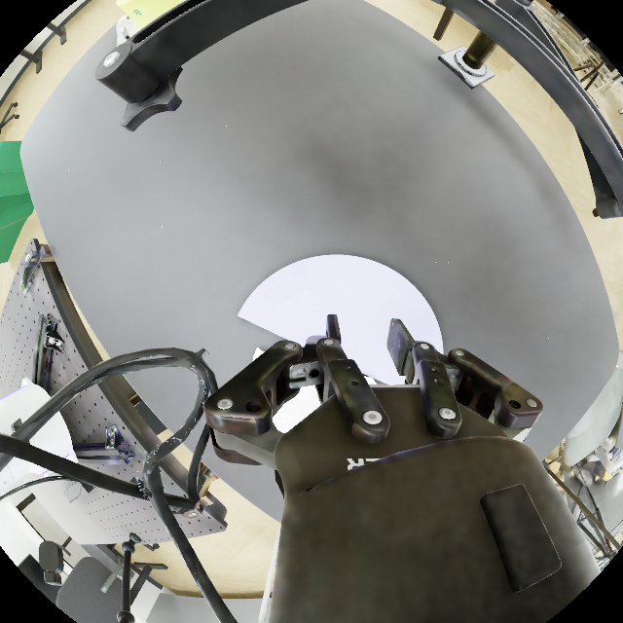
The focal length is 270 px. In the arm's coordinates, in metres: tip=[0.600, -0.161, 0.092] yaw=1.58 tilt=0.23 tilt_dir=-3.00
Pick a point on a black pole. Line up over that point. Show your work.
Black pole: pixel (468, 64)
Spot straight below the gripper: (349, 307)
Offset right in the image ≈ 0.159 m
Offset up in the image ≈ 0.363 m
Image right, in the arm's axes = (cos(yaw), sin(yaw)) = (cos(1.58), sin(1.58)) = (-0.009, 1.000)
Image up, in the arm's axes = (-sin(yaw), cos(yaw)) = (-1.000, -0.009)
Move = offset right × image right + offset up × image up = 0.159 × (-0.009, 1.000) + 0.363 × (-1.000, -0.009) = (-0.364, 0.156) m
Goal = tip + move = (0.600, -0.161) + (-0.364, 0.156) = (0.236, -0.005) m
Distance to move = √((-0.364)² + 0.156²) = 0.396 m
Lined up already (within 0.02 m)? 0.396 ≥ 0.02, so no
